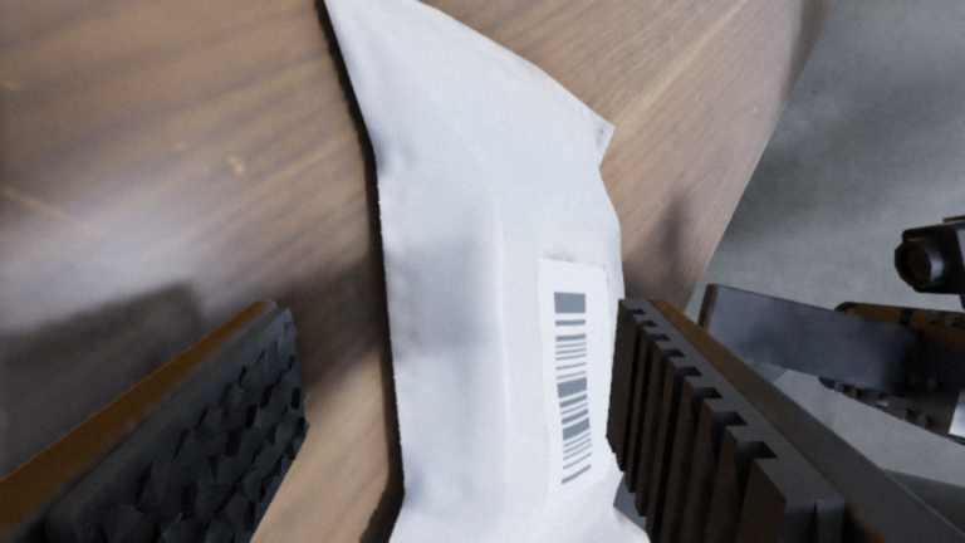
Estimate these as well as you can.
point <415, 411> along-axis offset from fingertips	3.5 cm
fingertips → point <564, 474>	6.8 cm
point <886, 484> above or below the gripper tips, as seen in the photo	below
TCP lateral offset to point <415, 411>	1.3 cm left
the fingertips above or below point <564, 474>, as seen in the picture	above
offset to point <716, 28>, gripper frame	16.0 cm right, 9.7 cm up, 26.6 cm forward
